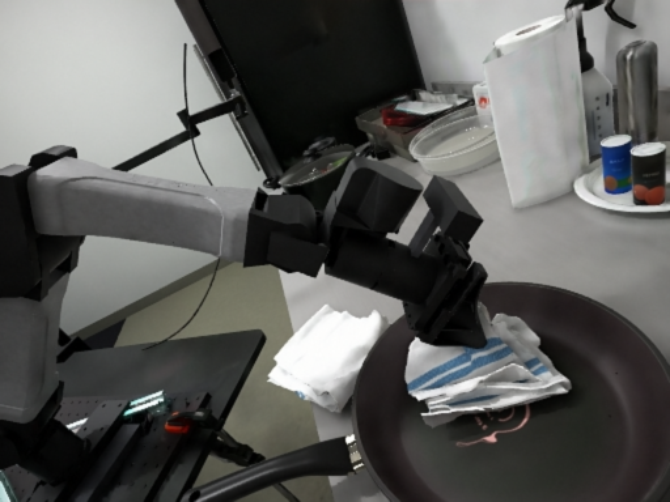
**In this picture, how far from the camera is the point at (x=432, y=468)?
A. 41 centimeters
B. 71 centimeters**
A

**At what distance from the camera does the steel grinder at (x=643, y=86) appear?
A. 39 centimeters
B. 132 centimeters
C. 88 centimeters
D. 58 centimeters**
D

**what is the distance from camera to the paper towel roll at (x=545, y=98) minus the distance to the point at (x=647, y=446)
A. 9 centimeters
B. 5 centimeters
C. 30 centimeters
D. 17 centimeters**
C

